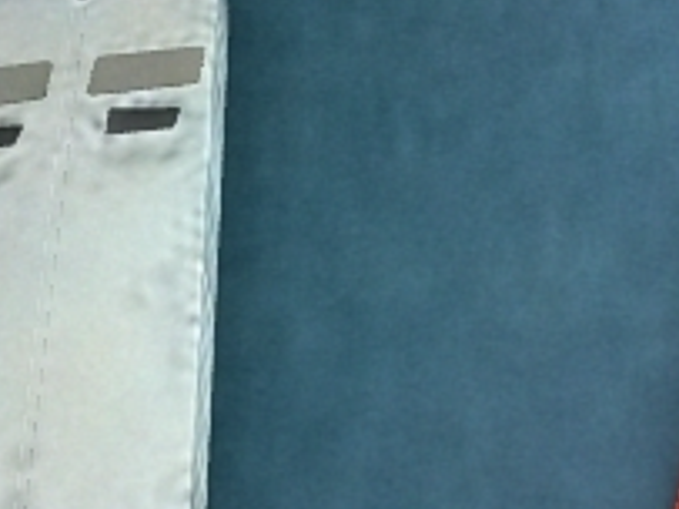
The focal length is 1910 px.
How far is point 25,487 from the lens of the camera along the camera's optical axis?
335mm

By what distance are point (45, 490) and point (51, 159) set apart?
7.5 centimetres

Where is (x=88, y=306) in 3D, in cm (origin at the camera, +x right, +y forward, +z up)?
(-4.5, 35.8, -0.9)

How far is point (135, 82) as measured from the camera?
15.40 inches

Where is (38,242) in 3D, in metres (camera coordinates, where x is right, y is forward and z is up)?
(-0.056, 0.369, 0.002)

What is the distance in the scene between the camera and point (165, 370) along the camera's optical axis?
0.346 m

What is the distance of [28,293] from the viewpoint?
361mm

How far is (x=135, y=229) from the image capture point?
368 mm

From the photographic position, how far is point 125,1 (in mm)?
407

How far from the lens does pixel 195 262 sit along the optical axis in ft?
1.183

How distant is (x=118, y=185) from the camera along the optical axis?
375mm
